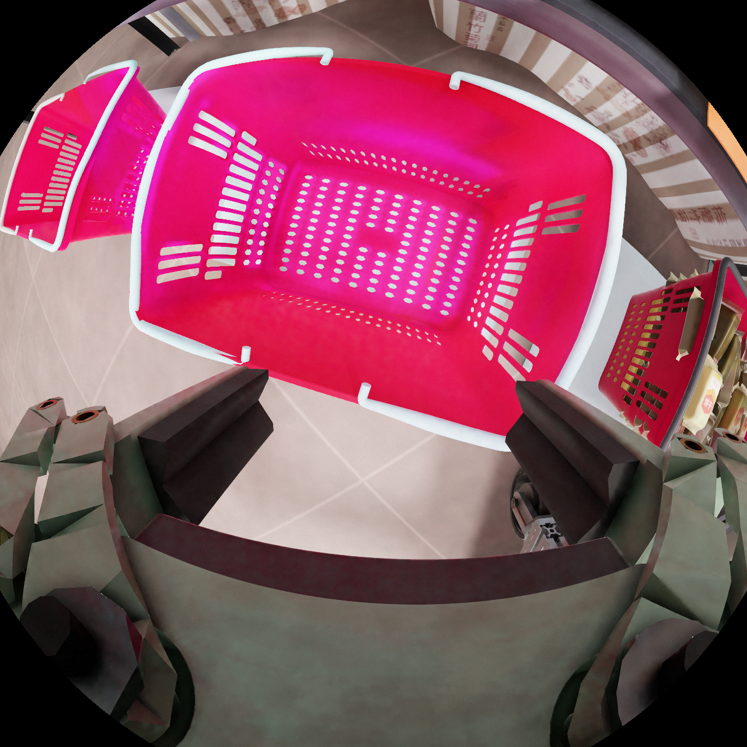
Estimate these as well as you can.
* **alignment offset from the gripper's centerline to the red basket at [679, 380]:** 313 mm to the right / 26 mm down
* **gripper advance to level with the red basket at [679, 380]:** 112 mm
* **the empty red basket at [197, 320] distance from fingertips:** 222 mm
